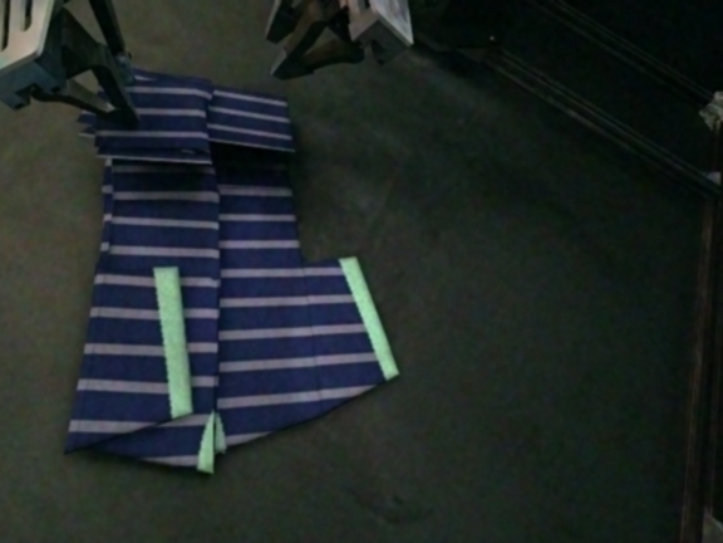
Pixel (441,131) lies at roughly 56.1 centimeters from the camera.
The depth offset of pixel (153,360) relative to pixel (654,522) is -10.4 centimeters.
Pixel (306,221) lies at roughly 45.4 centimeters from the camera.
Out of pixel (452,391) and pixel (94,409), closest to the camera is pixel (94,409).
